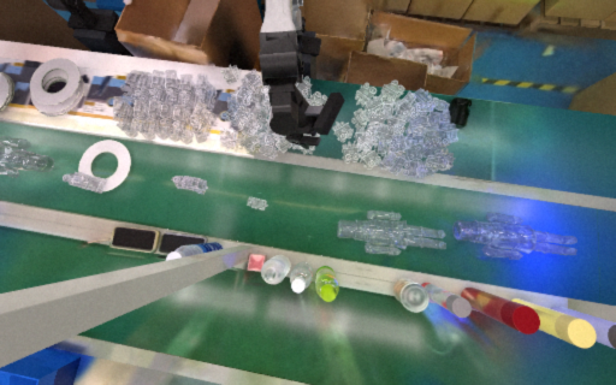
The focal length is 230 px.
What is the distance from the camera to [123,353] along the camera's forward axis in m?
0.736

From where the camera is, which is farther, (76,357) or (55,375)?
(76,357)

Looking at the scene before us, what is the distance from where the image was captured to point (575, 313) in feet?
2.099

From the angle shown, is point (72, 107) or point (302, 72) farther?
point (72, 107)

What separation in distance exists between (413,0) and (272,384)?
220.4cm

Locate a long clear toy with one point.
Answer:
(367, 230)

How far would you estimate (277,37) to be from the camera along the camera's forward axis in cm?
42.4

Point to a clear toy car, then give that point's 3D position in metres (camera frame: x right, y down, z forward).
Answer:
[449,137], at (0.448, -0.173, 0.725)

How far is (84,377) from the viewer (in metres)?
0.732

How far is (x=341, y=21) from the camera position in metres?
1.480

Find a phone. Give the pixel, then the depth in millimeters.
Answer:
(143,238), 781 millimeters

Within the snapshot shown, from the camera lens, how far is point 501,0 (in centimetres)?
144.5

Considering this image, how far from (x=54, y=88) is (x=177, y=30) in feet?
1.827

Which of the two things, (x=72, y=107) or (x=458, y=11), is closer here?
(x=72, y=107)

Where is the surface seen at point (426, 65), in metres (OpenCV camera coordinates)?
(0.560, -0.600, 1.082)

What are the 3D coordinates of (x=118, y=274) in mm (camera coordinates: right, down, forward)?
(-229, 100, 277)

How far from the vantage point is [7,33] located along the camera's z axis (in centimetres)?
117.8

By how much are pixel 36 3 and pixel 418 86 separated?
2123 mm

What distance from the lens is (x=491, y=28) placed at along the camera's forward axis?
5.256ft

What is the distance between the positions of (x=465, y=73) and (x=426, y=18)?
71.2cm

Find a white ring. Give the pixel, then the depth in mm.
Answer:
(116, 181), 826 mm
